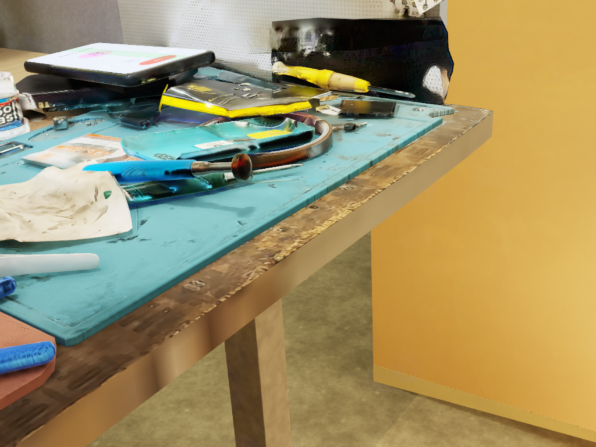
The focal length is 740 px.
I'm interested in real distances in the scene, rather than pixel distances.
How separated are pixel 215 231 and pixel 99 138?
16.6 centimetres

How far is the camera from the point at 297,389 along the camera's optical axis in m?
1.552

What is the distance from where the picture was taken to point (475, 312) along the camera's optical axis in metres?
1.350

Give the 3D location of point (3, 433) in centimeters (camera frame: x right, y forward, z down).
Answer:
(-9.2, 23.0, 6.5)

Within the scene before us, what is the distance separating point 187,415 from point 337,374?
33.2cm

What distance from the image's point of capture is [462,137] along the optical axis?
0.465 meters

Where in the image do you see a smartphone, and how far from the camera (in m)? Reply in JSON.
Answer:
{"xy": [121, 61], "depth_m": 0.525}

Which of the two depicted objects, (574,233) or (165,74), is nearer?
(165,74)

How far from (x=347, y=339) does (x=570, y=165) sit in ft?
2.425

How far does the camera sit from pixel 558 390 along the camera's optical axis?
1.315m

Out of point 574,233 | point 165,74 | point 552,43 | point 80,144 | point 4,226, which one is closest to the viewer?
point 4,226

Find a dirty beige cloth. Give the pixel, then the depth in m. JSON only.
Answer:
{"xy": [56, 214], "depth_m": 0.368}

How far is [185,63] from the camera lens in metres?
0.502

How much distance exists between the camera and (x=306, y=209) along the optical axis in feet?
1.224

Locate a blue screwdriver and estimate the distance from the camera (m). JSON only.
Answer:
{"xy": [159, 167], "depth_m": 0.371}

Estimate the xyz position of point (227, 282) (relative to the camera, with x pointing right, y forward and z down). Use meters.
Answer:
(-0.029, 0.309, 0.025)

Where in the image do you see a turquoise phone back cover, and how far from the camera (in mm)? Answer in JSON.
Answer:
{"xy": [179, 143], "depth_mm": 430}

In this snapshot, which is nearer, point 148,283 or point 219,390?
point 148,283

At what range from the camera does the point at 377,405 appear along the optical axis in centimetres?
149.2

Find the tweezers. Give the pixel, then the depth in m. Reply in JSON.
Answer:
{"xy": [9, 269], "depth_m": 0.309}

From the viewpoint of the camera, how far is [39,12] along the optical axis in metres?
0.748

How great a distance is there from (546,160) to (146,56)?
0.802 metres
